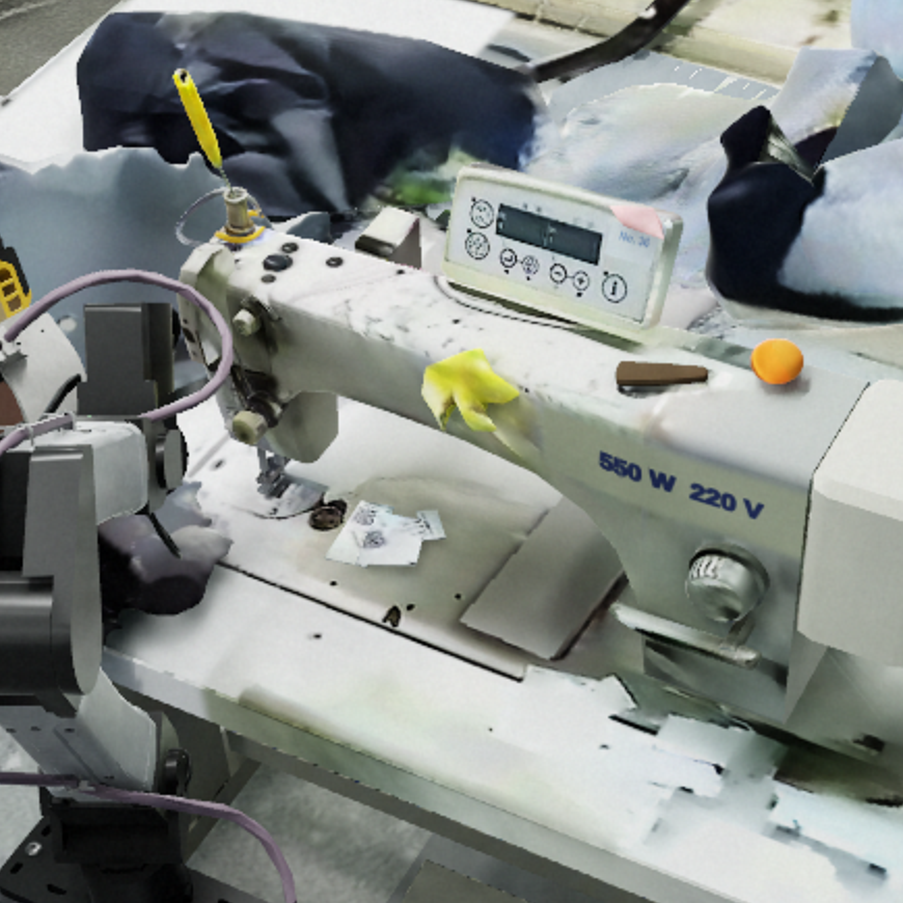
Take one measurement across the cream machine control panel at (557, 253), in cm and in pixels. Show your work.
Real size ≈ 8.2 cm
Endpoints: (543, 307), (575, 187)
Size in the image = √((575 − 543)² + (307 − 187)²) = 124 px
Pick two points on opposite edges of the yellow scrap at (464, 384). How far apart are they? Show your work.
Real size ≈ 5.7 cm
Endpoints: (449, 357), (492, 431)
Size in the image = √((492 − 449)² + (431 − 357)²) = 86 px
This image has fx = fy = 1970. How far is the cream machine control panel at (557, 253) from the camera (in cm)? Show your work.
Depth = focal length × real size / size in the image = 1970 × 8.2 / 124 = 130.3 cm
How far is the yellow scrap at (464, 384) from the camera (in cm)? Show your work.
Depth = focal length × real size / size in the image = 1970 × 5.7 / 86 = 130.6 cm
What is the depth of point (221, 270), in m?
1.367
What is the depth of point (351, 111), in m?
1.812
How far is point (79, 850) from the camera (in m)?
1.237
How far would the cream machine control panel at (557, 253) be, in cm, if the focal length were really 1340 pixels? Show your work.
Depth = focal length × real size / size in the image = 1340 × 8.2 / 124 = 88.6 cm
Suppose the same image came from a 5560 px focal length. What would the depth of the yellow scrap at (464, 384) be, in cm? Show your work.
Depth = focal length × real size / size in the image = 5560 × 5.7 / 86 = 368.5 cm
